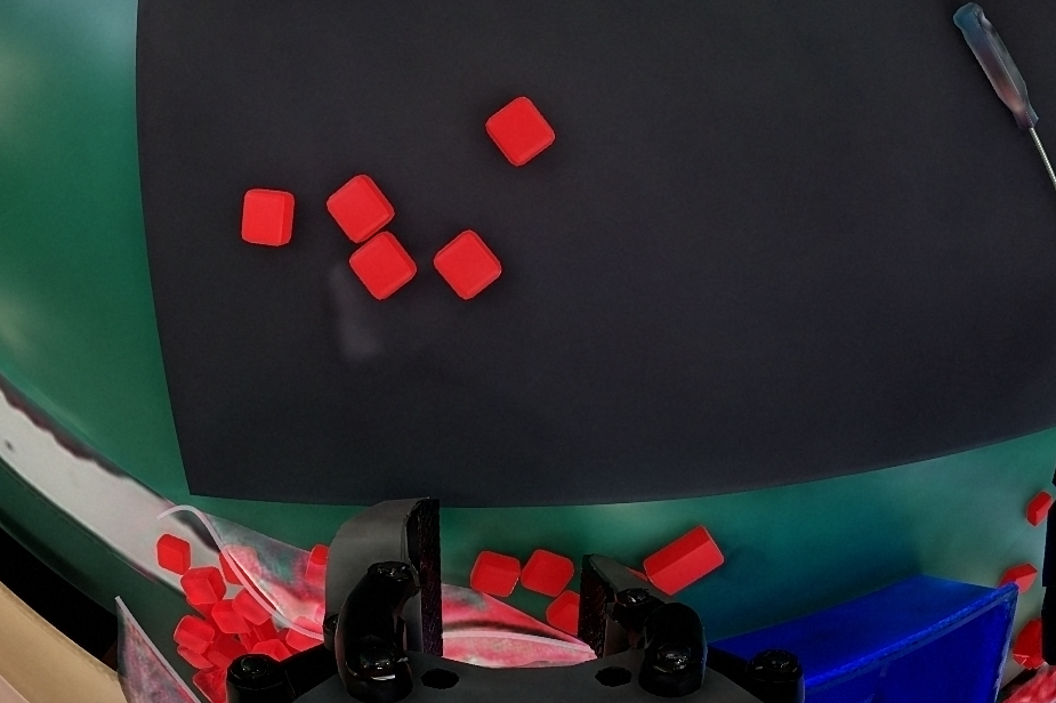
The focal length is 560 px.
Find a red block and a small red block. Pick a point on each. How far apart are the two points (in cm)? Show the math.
Red block: pixel (472, 268), depth ≈ 12.1 cm
Small red block: pixel (272, 216), depth ≈ 11.9 cm
Difference in the image plane ≈ 4.7 cm
Depth difference = 12.1 - 11.9 = 0.2 cm
Total distance = sqrt(difference in the image plane^2 + depth difference^2) = sqrt(4.7^2 + 0.2^2) = 4.7 cm
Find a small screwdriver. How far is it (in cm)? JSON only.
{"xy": [1015, 95], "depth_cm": 11.1}
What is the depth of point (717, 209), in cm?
12.6
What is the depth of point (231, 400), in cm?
13.5
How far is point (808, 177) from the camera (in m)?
0.125
